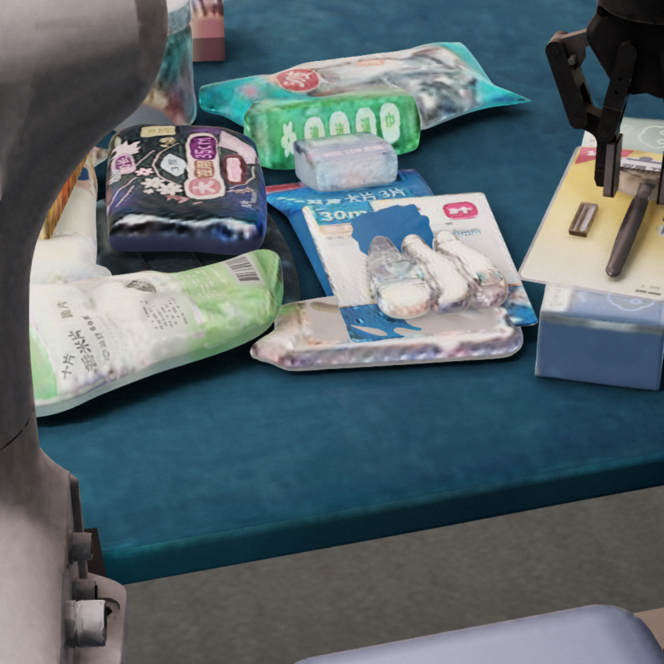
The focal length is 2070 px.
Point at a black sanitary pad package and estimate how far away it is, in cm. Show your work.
Position in the image: (219, 165)
Endpoints: (105, 186), (265, 191)
Size in the image = √((265 - 105)² + (191 - 186)²) = 160 px
Real size ≈ 11.1 cm
Distance from the camera = focal length · real size / size in the image = 2070 · 11.1 / 160 = 143.6 cm
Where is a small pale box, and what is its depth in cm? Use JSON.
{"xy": [373, 166], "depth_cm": 146.8}
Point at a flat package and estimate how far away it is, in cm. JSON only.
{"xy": [321, 323], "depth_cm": 131.3}
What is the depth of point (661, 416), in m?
1.258
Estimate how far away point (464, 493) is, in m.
1.201
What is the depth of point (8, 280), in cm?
92.2
